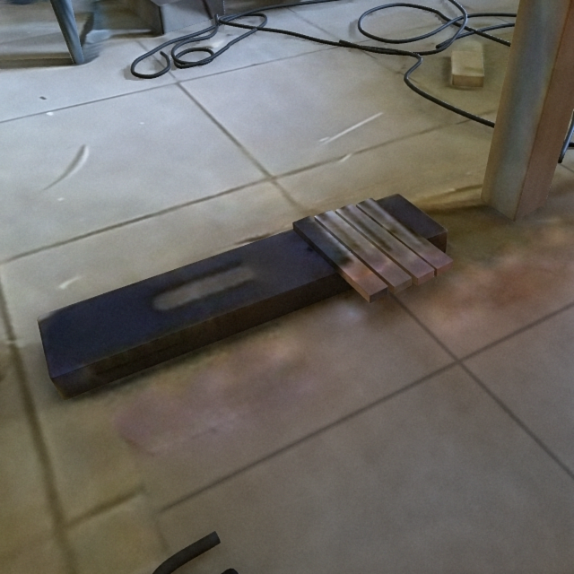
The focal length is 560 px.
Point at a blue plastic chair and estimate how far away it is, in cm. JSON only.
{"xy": [64, 18], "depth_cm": 90.6}
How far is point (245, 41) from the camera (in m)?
1.023
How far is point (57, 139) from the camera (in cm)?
76.4
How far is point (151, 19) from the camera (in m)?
1.078
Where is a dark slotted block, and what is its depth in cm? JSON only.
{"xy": [125, 329], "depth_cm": 46.8}
